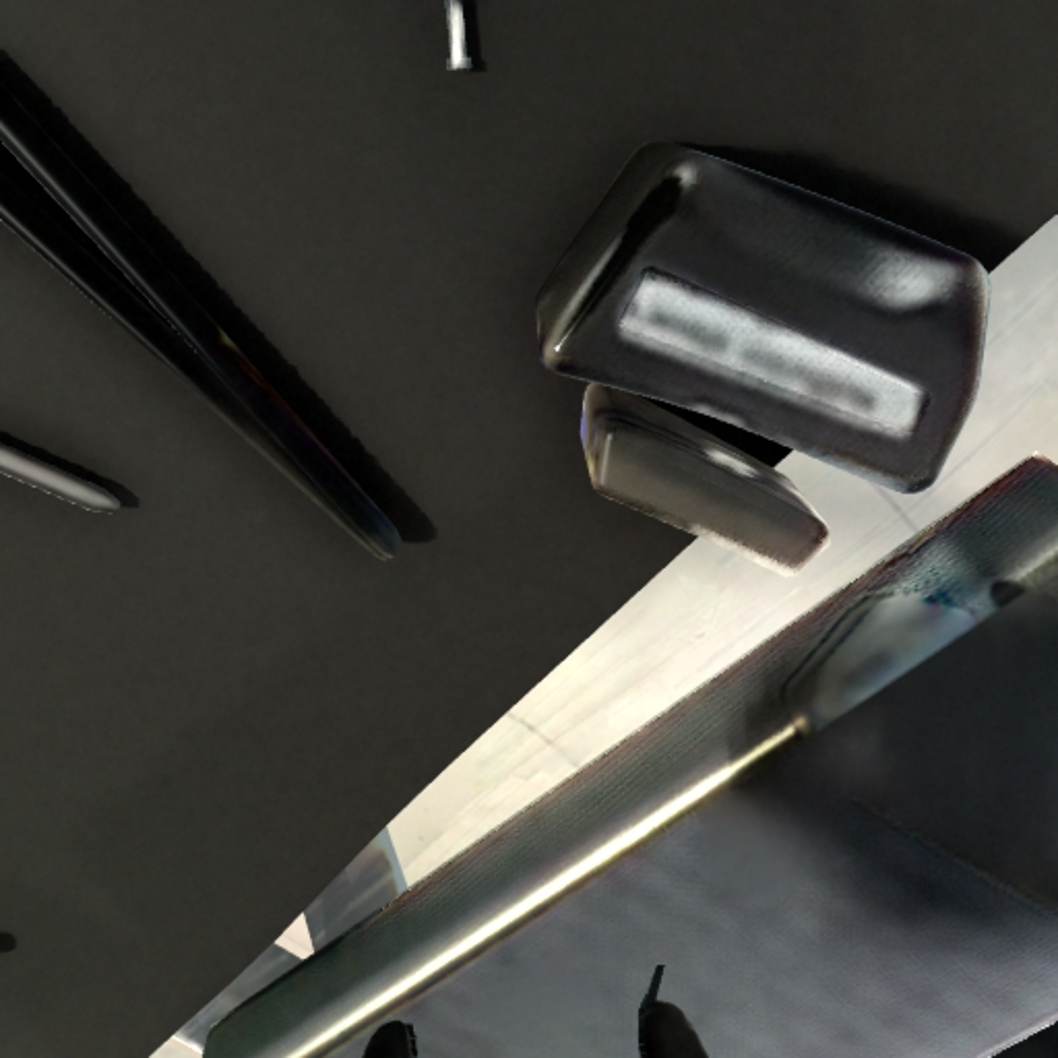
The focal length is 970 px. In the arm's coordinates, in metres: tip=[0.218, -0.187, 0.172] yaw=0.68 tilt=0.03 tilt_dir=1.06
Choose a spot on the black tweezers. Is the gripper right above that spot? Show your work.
Black tweezers: pixel (232, 401)
Where the gripper would land: (514, 616)
Offset right in the picture ≈ -0.043 m
Offset up in the picture ≈ 0.044 m
Picture right, in the arm's axes = (cos(yaw), sin(yaw)) = (cos(0.68), sin(0.68)) = (0.778, 0.629)
Picture up, in the arm's axes = (-sin(yaw), cos(yaw)) = (-0.629, 0.778)
Move = offset right × picture right + offset up × picture up = -0.043 × (0.778, 0.629) + 0.044 × (-0.629, 0.778) = (-0.061, 0.007) m
New position = tip + move = (0.218, -0.187) + (-0.061, 0.007) = (0.157, -0.180) m
Length of the move = √((-0.061)² + 0.007²) = 0.061 m
Lined up (within 0.02 m)? 0.061 ≥ 0.02, so no
